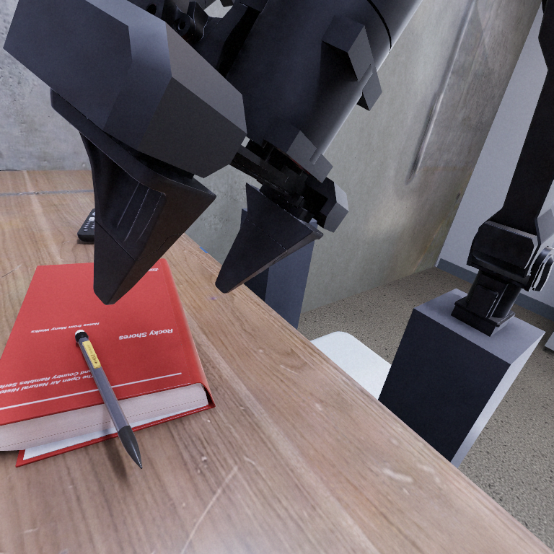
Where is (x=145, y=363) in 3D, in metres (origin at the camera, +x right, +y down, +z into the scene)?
(-0.114, 0.075, 0.285)

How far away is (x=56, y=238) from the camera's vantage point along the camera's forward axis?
55.4 centimetres

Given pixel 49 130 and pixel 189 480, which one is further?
pixel 49 130

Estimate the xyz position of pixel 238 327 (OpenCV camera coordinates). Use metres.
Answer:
(-0.048, 0.063, 0.405)

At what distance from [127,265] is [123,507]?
19.1cm

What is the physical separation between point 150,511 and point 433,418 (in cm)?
45.0

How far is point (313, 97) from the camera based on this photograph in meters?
0.132

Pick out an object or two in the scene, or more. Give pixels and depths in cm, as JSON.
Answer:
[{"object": "mechanical pencil", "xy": [118, 423], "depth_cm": 22.4}]

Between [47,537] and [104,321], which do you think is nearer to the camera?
[47,537]

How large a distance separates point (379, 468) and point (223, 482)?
0.126m

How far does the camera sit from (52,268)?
1.309 ft

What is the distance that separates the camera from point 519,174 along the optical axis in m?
0.371

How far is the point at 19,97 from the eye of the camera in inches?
32.25

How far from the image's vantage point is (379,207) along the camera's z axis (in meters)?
1.984

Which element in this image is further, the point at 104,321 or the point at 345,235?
the point at 345,235

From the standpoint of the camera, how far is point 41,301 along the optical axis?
34.1 centimetres

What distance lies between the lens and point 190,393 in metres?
0.282

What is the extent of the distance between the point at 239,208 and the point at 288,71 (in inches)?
49.91
